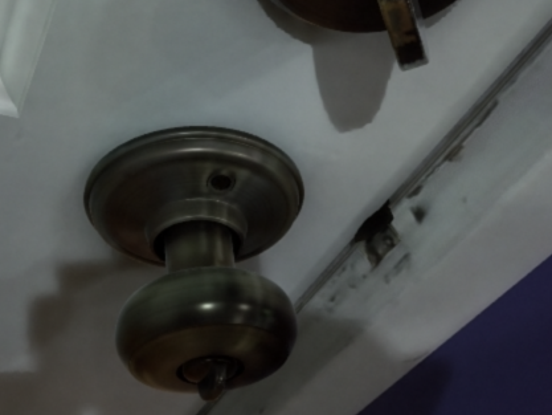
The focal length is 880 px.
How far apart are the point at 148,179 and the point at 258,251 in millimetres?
53

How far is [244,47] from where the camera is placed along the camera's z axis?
0.754ft

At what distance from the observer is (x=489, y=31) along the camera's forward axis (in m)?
0.233

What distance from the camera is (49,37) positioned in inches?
8.70

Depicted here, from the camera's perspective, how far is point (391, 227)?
0.297m

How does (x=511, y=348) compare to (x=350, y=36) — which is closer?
(x=350, y=36)

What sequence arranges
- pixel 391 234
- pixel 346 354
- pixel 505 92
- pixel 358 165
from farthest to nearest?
pixel 346 354
pixel 391 234
pixel 358 165
pixel 505 92

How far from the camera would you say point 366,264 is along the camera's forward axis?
312 mm

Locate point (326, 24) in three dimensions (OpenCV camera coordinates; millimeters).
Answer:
(12, -44, 214)

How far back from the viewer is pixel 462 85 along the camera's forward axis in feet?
0.819

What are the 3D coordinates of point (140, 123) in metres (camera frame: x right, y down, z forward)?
(-0.038, -0.024, 0.250)

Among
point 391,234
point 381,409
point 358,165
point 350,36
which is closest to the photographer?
point 350,36

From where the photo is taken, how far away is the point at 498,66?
245 millimetres

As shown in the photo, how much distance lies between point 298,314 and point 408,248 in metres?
0.068

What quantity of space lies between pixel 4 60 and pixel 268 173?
80 millimetres

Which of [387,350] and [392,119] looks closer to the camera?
[392,119]

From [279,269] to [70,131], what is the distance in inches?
4.04

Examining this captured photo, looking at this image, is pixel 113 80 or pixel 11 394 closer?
pixel 113 80

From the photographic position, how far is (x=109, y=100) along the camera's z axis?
0.791ft

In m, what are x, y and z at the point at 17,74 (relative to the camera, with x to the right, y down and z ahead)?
(-0.069, -0.036, 0.235)

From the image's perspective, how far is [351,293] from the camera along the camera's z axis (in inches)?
12.64

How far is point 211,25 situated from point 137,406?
0.767 ft

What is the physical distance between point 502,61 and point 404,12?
0.256ft
